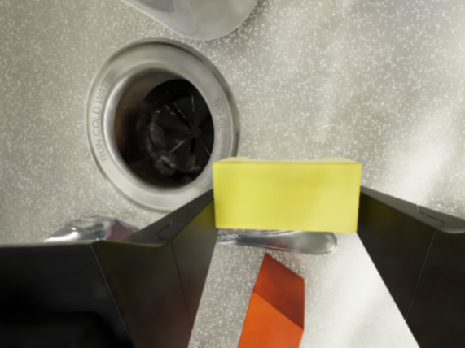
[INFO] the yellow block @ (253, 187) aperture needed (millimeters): 29
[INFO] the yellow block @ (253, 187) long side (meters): 0.06
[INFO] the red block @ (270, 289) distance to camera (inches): 5
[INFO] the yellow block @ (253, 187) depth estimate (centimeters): 9
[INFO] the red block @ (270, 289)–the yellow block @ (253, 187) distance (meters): 0.07
